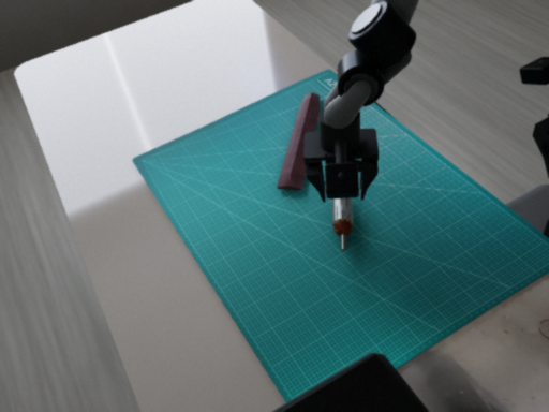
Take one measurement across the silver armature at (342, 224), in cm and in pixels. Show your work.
True size: about 3.1 cm
Endpoints: (332, 224), (352, 224)
Apparent size = 352 - 332 = 20 px
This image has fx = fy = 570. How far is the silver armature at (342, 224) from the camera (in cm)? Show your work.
Distance = focal length * true size / apparent size = 570 * 3.1 / 20 = 88.3 cm
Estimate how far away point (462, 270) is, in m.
0.803
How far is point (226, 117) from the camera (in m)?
1.114
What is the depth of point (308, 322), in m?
0.778
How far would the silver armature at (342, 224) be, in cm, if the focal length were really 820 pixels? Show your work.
Distance = focal length * true size / apparent size = 820 * 3.1 / 20 = 127.1 cm
